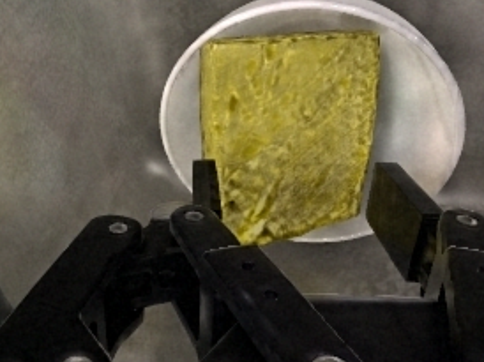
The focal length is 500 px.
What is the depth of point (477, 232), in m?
0.116
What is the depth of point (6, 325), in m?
0.088
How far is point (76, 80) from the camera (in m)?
0.223
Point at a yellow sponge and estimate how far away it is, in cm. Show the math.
Location: (318, 96)
Edge pixels: (289, 33), (289, 238)
Size in pixels = 238 - 33 = 205 px
Actual size: about 8.5 cm
Depth = focal length * actual size / size in pixels = 500 * 8.5 / 205 = 20.7 cm
